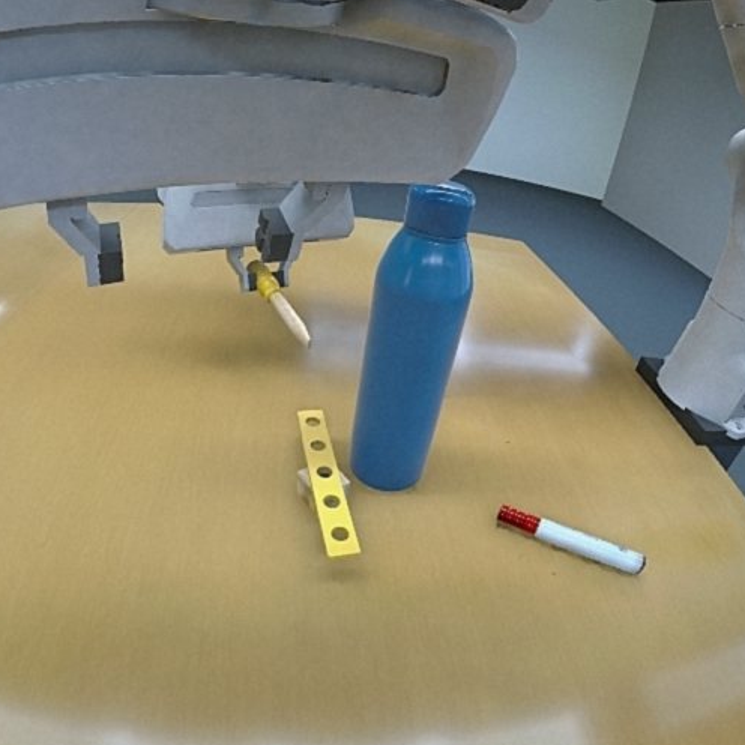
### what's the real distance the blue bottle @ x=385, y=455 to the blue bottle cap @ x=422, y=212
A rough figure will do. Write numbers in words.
Nineteen centimetres

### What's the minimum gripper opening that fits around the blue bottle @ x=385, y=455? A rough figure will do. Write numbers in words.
Six centimetres

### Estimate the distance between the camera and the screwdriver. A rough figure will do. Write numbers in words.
Forty-five centimetres

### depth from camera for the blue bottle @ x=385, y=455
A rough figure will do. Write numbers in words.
Thirty-eight centimetres

